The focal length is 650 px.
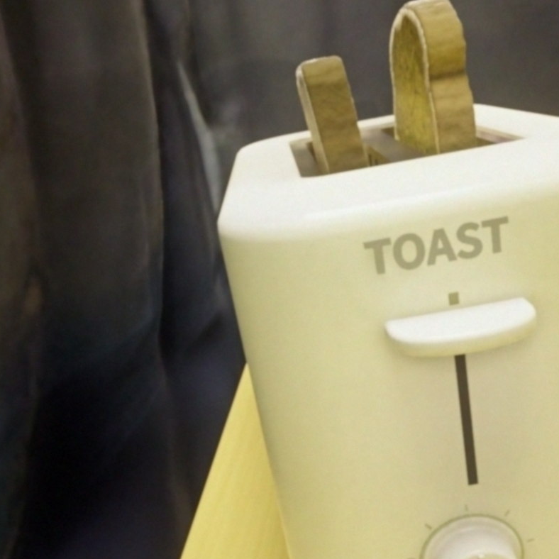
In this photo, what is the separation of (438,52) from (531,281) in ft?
0.338

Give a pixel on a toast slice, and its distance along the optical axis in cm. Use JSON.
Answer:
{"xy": [328, 130], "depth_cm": 23.5}

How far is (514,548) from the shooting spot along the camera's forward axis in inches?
7.96

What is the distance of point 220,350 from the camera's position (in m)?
0.915

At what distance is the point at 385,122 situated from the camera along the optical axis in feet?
1.181

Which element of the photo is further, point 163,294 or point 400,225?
point 163,294

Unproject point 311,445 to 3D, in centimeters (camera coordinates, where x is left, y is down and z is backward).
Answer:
(-1.0, 5.1, -20.0)

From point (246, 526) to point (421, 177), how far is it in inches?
7.85

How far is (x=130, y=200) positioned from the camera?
68.8 cm

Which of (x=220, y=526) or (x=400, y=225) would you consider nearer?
(x=400, y=225)

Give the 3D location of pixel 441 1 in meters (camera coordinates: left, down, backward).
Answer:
(-0.062, -0.105, -0.251)

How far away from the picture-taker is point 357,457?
0.643 feet

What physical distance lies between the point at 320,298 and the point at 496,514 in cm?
9.1

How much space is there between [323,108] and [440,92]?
0.151ft

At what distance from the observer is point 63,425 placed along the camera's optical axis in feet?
2.362

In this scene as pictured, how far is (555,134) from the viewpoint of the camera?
8.68 inches

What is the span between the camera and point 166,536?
795mm
